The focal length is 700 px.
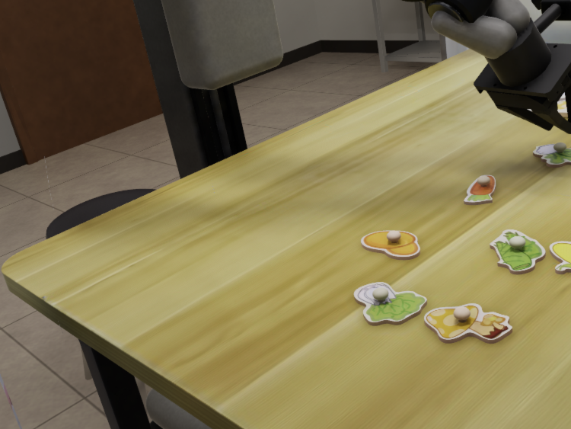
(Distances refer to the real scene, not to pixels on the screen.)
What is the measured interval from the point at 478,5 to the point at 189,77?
1.811 feet

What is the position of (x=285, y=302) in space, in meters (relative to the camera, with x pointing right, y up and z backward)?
(0.000, -0.078, -0.622)

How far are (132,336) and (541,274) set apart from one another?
0.35 m

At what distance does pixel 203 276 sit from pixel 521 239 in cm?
30.2

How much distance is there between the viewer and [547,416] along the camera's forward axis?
0.44m

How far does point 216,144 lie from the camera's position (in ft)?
4.18

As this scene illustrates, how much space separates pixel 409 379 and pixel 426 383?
0.01 m

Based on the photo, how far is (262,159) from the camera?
99.3cm

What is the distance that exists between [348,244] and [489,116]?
393 millimetres

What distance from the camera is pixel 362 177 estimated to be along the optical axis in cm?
86.1

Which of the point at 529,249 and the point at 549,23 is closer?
the point at 529,249

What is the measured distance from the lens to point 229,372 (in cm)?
54.1

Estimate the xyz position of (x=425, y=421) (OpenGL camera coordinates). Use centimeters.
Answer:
(9.0, -13.4, -45.3)

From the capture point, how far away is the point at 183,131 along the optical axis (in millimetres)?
1270

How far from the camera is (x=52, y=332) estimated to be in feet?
7.18

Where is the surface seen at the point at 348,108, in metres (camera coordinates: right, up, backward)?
(0.103, 0.173, -1.148)

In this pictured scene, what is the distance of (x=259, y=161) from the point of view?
3.236ft

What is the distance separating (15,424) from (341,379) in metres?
1.53

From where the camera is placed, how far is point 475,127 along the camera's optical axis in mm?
949

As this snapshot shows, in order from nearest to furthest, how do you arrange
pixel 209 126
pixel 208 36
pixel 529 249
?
pixel 529 249 → pixel 208 36 → pixel 209 126

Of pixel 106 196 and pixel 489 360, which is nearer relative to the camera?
pixel 489 360

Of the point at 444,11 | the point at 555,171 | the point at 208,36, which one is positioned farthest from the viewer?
the point at 208,36
